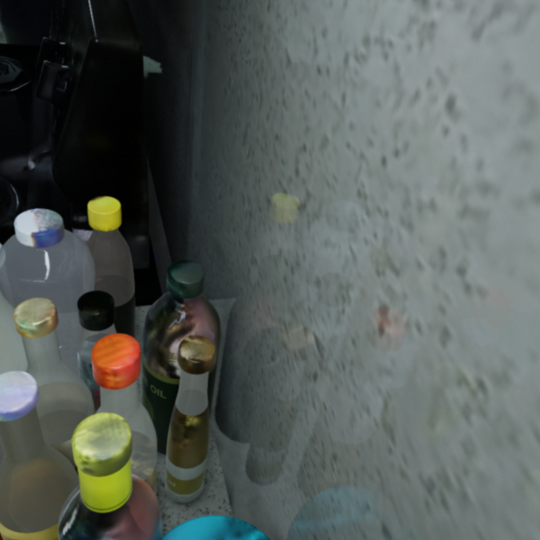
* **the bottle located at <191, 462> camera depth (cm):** 46.7
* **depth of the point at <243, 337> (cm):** 42.7
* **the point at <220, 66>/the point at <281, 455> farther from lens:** point at <220, 66>
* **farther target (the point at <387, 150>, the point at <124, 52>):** point at <124, 52>
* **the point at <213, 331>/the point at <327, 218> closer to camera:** point at <327, 218>
